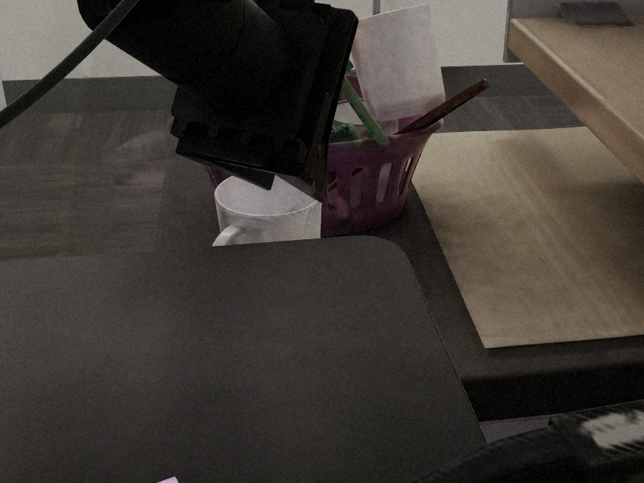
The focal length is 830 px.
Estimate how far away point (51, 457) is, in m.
0.242
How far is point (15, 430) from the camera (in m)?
0.252
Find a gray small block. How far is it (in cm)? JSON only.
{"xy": [597, 14], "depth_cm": 76.3}
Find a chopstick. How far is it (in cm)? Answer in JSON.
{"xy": [428, 116], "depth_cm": 63.7}
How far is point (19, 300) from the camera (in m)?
0.311
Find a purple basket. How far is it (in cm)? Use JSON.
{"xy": [413, 146], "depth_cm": 65.9}
